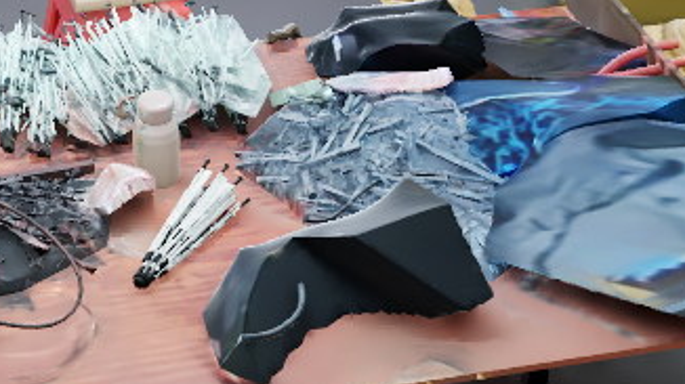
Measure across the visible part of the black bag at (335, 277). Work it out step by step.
Real size ≈ 37.0 cm
Opposite edges: (206, 325), (462, 230)
Size in pixels = √((462 − 206)² + (325 − 230)²) = 273 px
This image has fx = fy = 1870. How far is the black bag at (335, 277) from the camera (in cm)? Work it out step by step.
Distance from the camera = focal length × real size ÷ size in pixels = 1870 × 37.0 ÷ 273 = 253.4 cm
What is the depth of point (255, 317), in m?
2.511
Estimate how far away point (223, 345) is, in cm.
250.0
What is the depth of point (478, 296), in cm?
252.2
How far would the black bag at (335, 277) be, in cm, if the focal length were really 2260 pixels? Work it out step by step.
Distance from the camera = focal length × real size ÷ size in pixels = 2260 × 37.0 ÷ 273 = 306.3 cm
